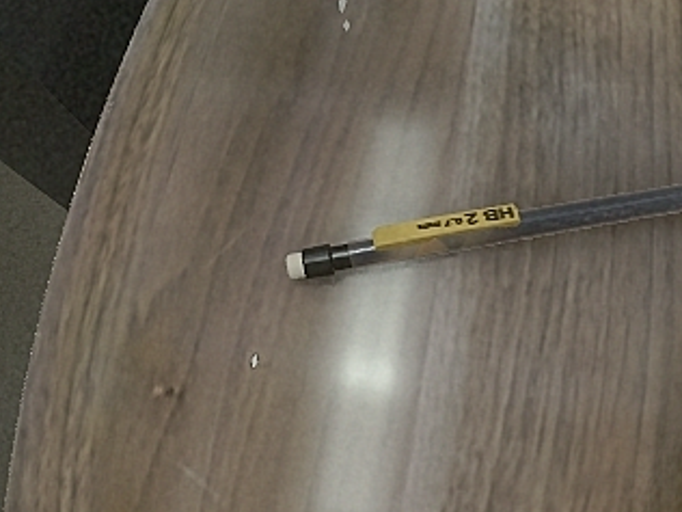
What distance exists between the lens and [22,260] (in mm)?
1152

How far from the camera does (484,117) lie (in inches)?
6.37

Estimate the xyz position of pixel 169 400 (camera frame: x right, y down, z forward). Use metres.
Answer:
(-0.044, 0.036, 0.149)

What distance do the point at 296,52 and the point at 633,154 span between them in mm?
101

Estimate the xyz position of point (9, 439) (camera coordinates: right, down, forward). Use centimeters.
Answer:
(-65.3, 34.7, 104.5)

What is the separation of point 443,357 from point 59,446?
10.5 centimetres

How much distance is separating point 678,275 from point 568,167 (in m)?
0.041

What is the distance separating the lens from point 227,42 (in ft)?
0.589

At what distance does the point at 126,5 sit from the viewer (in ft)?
1.406

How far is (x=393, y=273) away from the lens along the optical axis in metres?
0.152

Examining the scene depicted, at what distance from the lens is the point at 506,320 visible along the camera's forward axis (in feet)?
0.475

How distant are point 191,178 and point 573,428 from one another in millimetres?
120

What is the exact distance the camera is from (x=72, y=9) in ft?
1.194

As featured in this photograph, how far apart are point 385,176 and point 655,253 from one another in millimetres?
74

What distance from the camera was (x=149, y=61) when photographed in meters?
0.181

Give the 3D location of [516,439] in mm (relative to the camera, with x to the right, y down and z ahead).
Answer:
(41, 43, 136)

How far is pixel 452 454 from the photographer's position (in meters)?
0.137
